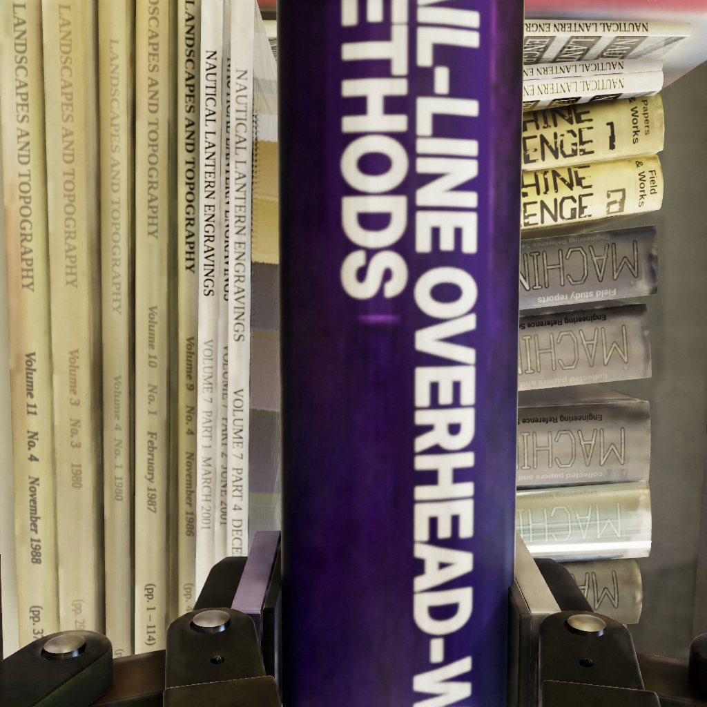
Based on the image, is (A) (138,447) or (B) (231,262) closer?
(B) (231,262)

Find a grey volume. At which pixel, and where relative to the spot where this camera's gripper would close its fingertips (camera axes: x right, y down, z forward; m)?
(551, 262), offset (0.095, -0.090, 0.254)

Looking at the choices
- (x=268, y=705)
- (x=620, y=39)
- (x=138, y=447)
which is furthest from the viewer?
(x=620, y=39)

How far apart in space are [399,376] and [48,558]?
0.177 meters

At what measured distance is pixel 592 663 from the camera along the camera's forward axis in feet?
0.326

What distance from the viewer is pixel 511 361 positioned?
4.82 inches

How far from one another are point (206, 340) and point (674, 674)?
163 mm

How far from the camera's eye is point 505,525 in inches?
4.90

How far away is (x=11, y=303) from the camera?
23.7 centimetres

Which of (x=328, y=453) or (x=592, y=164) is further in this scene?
(x=592, y=164)

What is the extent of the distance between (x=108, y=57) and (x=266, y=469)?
0.142 m

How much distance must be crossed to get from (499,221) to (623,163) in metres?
0.319

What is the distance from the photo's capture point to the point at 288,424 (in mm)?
122

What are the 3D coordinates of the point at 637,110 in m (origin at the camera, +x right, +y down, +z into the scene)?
(0.142, -0.122, 0.403)

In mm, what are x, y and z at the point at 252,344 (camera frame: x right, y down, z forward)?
(-28, -2, 224)

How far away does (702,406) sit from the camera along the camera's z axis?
58.8 cm

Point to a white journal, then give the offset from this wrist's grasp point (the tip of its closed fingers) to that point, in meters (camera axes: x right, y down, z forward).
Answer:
(209, 257), offset (-0.048, -0.072, 0.079)

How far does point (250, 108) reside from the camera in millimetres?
209

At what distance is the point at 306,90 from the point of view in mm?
116
